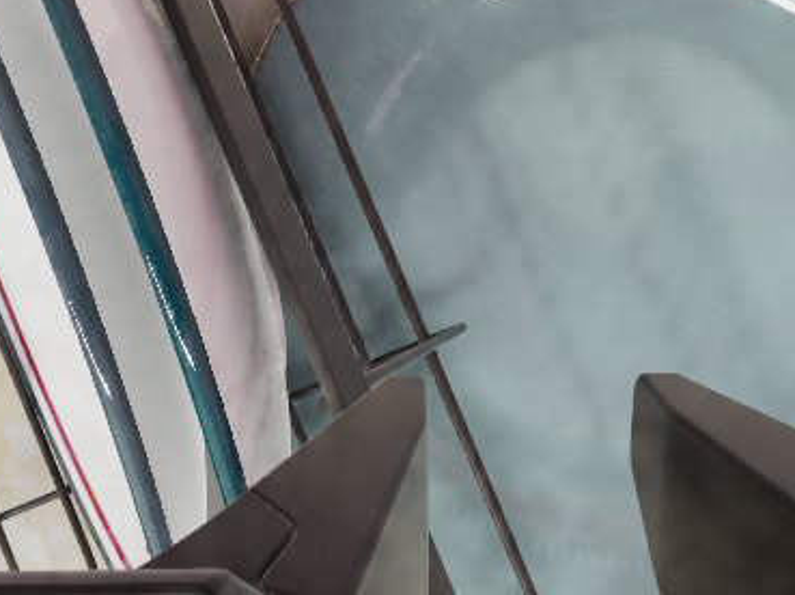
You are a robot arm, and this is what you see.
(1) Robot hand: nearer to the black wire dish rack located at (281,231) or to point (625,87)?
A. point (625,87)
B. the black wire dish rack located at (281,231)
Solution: B. the black wire dish rack located at (281,231)
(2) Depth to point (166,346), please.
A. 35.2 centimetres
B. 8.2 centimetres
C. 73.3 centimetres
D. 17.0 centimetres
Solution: D. 17.0 centimetres
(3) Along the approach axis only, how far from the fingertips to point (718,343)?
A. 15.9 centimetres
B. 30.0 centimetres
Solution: A. 15.9 centimetres
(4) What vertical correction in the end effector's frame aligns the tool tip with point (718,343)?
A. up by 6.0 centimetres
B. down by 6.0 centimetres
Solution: B. down by 6.0 centimetres
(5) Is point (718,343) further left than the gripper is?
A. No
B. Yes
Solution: A. No
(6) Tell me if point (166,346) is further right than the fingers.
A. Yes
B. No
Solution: B. No
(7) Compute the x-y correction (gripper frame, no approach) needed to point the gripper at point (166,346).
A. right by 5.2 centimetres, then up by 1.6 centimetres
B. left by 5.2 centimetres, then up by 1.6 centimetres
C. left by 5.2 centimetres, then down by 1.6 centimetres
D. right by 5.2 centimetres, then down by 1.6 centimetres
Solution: C. left by 5.2 centimetres, then down by 1.6 centimetres
